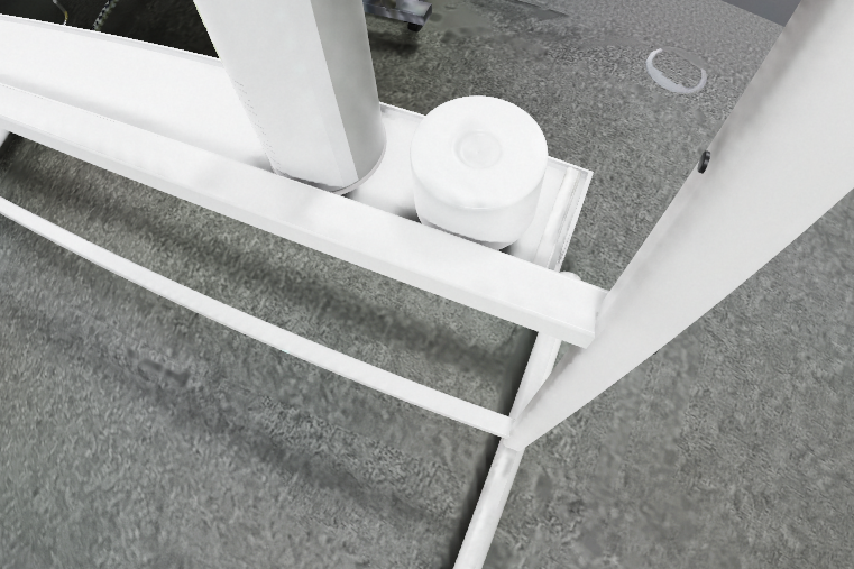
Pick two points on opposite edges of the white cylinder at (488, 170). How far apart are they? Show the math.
Real size ≈ 6.2 cm
Edge pixels: (410, 145), (540, 188)
Size in pixels = √((540 - 410)² + (188 - 145)²) = 137 px
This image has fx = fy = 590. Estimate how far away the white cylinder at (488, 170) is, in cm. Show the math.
Depth = focal length × real size / size in pixels = 590 × 6.2 / 137 = 26.7 cm
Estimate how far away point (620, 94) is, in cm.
114.1
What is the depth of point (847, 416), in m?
0.933
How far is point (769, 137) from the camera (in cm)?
10.5
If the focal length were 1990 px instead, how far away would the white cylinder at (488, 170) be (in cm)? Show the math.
Depth = focal length × real size / size in pixels = 1990 × 6.2 / 137 = 90.1 cm
